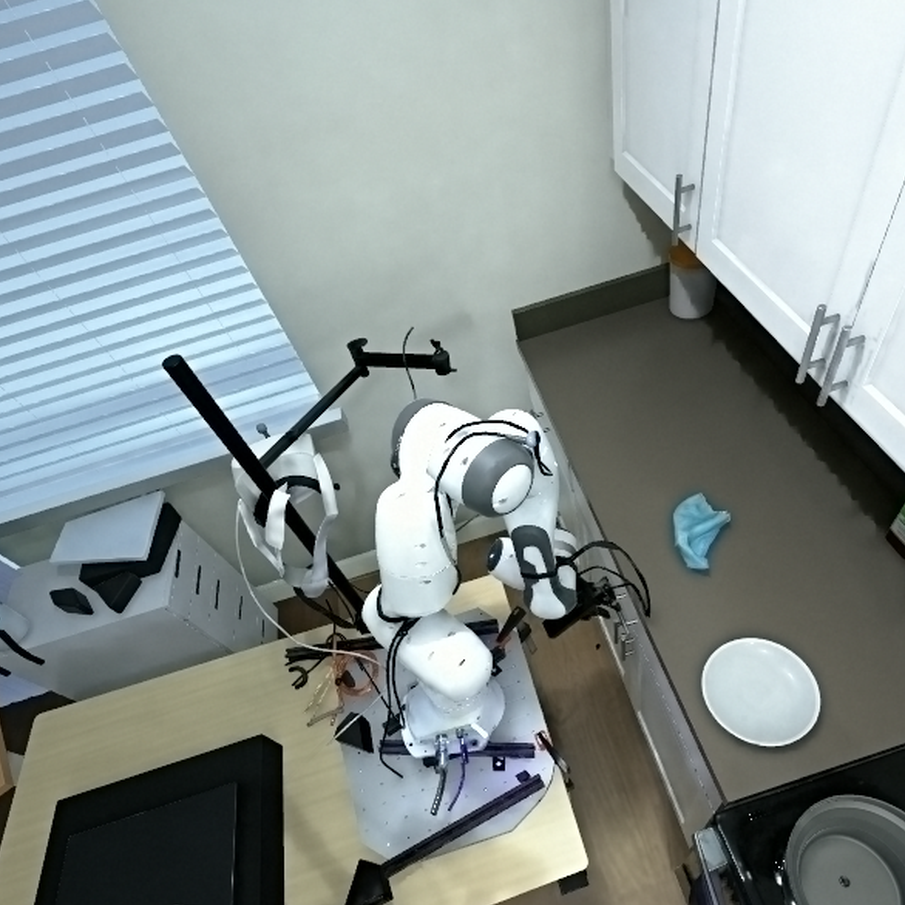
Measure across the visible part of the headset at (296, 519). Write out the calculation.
Physical size ~ 16.2 cm
Opposite edges: (250, 536), (336, 505)
Size in pixels = sqrt((336 - 250)**2 + (536 - 505)**2) = 91 px
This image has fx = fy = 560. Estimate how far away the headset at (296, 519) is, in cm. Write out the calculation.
Distance from the camera = focal length * physical size / size in pixels = 560 * 16.2 / 91 = 99.7 cm
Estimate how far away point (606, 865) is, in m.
1.707
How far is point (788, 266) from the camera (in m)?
0.862
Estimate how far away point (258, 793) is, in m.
1.105
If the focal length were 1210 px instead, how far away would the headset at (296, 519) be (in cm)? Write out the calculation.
Distance from the camera = focal length * physical size / size in pixels = 1210 * 16.2 / 91 = 215.4 cm
